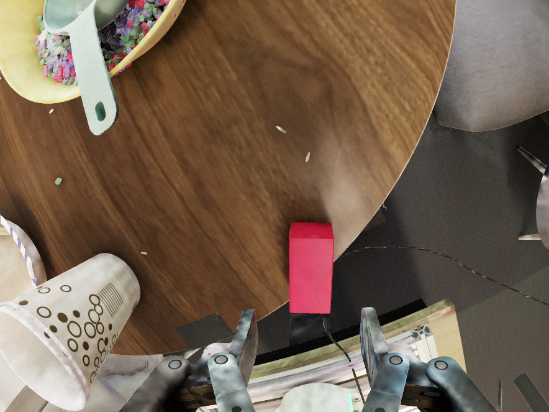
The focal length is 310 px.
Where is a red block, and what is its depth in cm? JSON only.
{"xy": [315, 247], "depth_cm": 19.6}
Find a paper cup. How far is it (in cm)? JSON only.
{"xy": [40, 364], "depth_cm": 14.9}
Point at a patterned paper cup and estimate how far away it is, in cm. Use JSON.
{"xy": [86, 326], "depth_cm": 15.2}
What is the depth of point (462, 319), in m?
1.471
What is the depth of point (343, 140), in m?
0.209
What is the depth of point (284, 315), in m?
1.432
